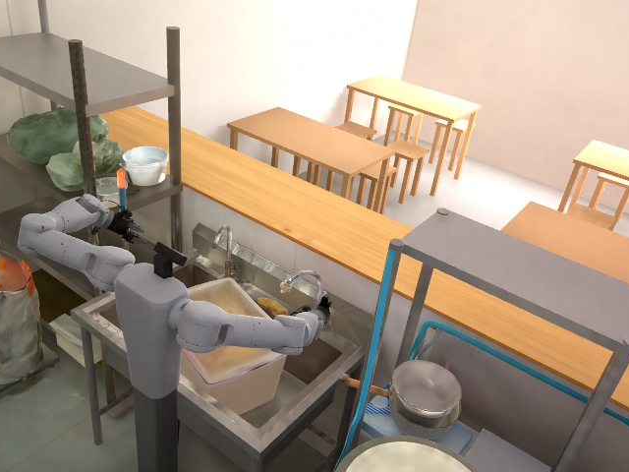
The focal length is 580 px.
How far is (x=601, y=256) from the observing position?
324.7 centimetres

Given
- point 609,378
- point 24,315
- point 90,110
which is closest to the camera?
point 609,378

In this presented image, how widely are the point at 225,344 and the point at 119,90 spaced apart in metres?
1.195

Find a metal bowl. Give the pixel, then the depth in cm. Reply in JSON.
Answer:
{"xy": [421, 379], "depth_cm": 201.5}

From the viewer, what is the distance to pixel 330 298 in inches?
93.20

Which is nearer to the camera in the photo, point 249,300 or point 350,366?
point 350,366

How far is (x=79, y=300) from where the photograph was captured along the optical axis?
323.0 cm

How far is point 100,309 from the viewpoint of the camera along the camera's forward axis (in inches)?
92.06

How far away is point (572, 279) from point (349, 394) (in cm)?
118.5

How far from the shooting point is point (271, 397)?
2.331 metres

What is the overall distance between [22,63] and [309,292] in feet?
5.067

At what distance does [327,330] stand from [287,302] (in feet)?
0.750

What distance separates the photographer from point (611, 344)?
4.393 feet

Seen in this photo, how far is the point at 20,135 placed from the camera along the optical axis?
8.254 feet

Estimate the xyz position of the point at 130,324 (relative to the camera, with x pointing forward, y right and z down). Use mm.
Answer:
(1735, -553, 267)

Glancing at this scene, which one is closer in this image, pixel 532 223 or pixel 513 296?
pixel 513 296

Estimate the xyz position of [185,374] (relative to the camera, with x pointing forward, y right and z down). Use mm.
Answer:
(2257, -504, 538)

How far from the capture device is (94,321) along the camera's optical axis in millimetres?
2251
